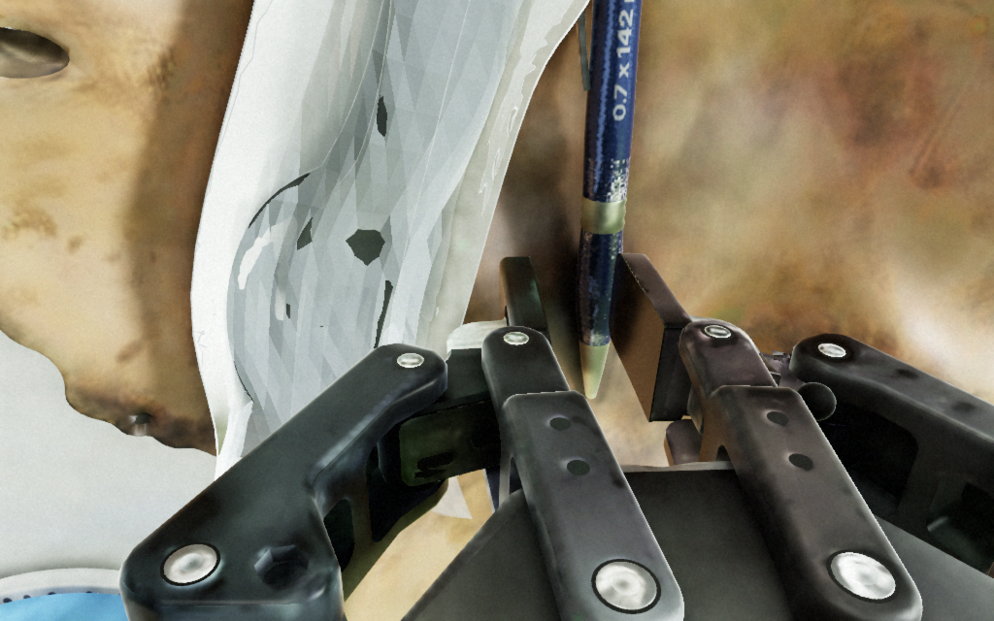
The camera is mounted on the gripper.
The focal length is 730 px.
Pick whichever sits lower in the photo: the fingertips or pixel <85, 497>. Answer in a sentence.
Pixel <85, 497> is lower in the photo.
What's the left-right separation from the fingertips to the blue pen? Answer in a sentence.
It comes to 0.01m to the right.
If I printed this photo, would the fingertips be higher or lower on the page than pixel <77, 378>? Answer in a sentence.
In the photo, the fingertips appear higher than pixel <77, 378>.
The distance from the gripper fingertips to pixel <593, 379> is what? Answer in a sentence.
It measures 0.04m.
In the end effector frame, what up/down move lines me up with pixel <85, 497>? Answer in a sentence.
Nudge it 0.06m down.
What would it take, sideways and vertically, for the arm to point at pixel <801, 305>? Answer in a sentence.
Adjust 0.07m to the right and 0.02m down.
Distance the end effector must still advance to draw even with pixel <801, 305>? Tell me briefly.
Approximately 0.02m.
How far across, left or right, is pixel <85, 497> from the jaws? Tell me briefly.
Best guess: 0.13m to the left.
